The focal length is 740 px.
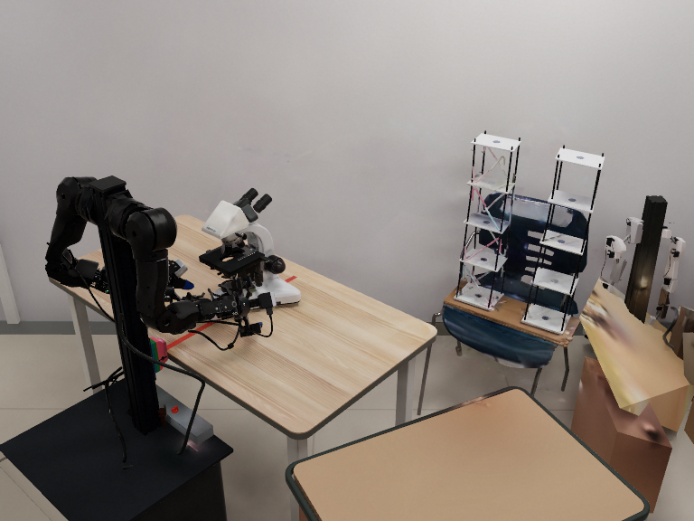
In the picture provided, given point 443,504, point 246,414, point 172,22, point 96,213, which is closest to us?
point 443,504

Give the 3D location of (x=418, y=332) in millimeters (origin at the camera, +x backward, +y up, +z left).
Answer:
(-2192, -212, -212)

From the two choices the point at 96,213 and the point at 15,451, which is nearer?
the point at 96,213

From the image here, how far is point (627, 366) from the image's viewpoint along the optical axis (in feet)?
8.559

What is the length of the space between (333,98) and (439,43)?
0.447 meters

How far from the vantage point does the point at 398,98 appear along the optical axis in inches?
112.89

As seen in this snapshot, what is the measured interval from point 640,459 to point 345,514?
124.7cm

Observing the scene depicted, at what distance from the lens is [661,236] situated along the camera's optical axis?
299.7cm

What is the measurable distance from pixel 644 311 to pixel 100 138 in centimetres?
235.9

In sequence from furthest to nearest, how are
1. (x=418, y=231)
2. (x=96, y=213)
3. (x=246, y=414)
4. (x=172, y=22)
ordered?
(x=418, y=231) > (x=246, y=414) > (x=172, y=22) > (x=96, y=213)

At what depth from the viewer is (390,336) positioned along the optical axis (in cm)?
217.1

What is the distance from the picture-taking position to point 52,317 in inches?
132.89

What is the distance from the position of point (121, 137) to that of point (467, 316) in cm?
153.1

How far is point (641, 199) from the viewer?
307.9cm

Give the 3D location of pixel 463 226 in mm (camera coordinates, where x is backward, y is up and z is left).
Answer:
(-3143, 144, -492)

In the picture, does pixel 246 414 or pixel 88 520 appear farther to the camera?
pixel 246 414

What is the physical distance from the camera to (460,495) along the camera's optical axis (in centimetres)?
163.6

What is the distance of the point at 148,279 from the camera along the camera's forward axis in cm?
173.5

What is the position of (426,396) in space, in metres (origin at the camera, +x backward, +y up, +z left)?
(-3.037, -0.557, -0.327)

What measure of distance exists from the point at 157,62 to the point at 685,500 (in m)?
2.467

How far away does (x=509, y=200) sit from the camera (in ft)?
9.436

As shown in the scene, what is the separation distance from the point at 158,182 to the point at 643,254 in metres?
2.009

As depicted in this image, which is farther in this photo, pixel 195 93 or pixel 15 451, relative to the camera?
pixel 195 93
